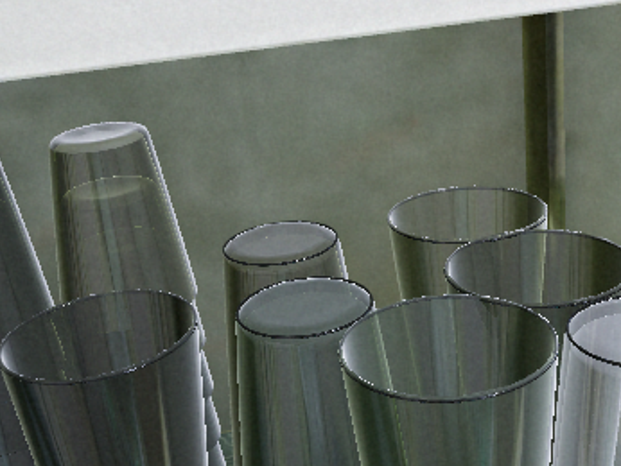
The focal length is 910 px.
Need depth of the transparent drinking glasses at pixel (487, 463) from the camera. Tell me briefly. 340 mm or so.
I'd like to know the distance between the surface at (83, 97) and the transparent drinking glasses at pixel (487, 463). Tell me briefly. 293 mm
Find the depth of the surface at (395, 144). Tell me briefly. Roughly 532 mm from the viewpoint.
